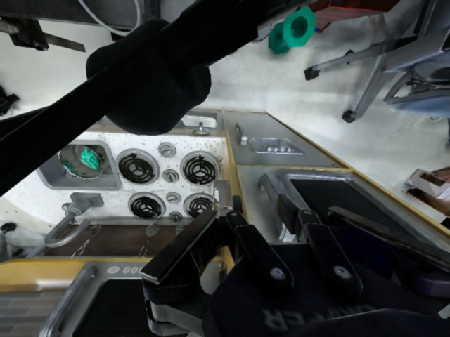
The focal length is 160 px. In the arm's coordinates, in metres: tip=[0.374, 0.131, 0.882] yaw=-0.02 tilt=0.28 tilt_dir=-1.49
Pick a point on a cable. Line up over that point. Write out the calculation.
Cable: at (138, 6)
Where the gripper would land: (224, 100)
Offset right in the image ~ -0.134 m
Offset up in the image ~ 0.197 m
Image right, in the arm's axes = (cos(yaw), sin(yaw)) = (cos(-0.02), sin(-0.02)) = (1.000, -0.020)
Image up, in the arm's axes = (-sin(yaw), cos(yaw)) = (0.020, 1.000)
Move = offset right * image right + offset up * image up = -0.134 * (1.000, -0.020) + 0.197 * (0.020, 1.000) = (-0.130, 0.200) m
Target = tip + move = (0.374, 0.131) + (-0.130, 0.200) = (0.244, 0.331) m
Length of the move = sqrt((-0.130)**2 + 0.200**2) = 0.239 m
Lined up before moving (within 0.02 m)? 0.239 >= 0.02, so no
